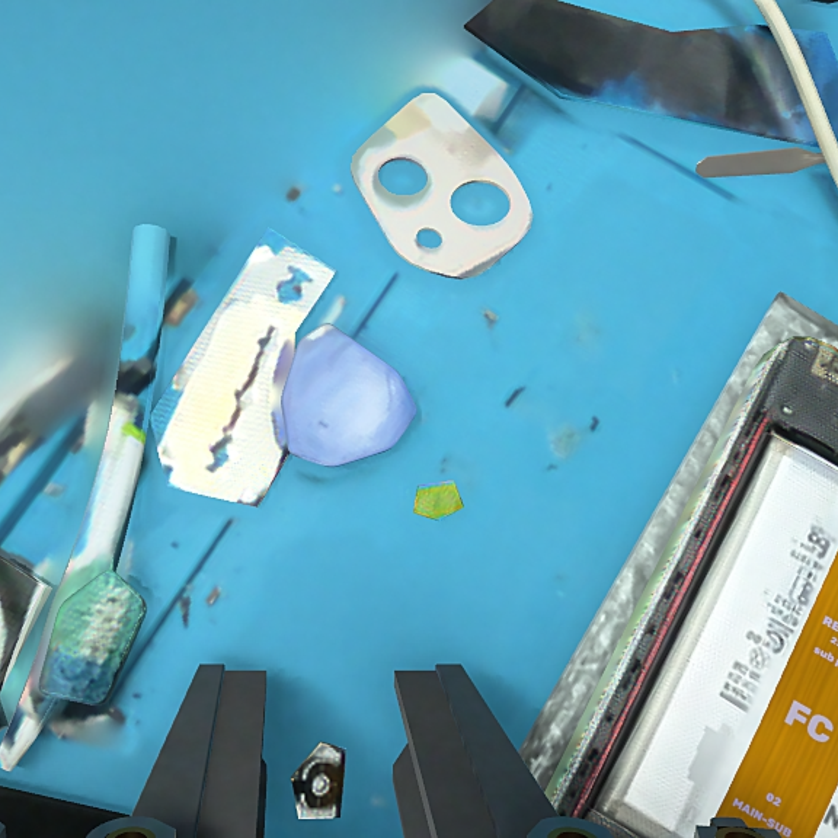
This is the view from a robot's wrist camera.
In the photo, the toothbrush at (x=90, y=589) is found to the left of the gripper.
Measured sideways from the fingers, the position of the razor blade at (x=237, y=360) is 0.7 inches to the left.
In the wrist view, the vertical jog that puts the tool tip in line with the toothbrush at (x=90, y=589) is 0.9 inches up.
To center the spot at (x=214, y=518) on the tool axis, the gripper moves 0.9 inches to the left and 1.2 inches up.
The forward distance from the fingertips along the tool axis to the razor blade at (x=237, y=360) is 1.5 inches.
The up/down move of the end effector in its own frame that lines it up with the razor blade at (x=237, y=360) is 2.5 inches up.
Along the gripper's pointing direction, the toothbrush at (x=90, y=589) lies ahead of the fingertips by 0.5 inches.
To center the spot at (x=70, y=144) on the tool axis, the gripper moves 2.2 inches to the left and 4.3 inches up.
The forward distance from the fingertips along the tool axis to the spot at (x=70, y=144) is 2.3 inches.
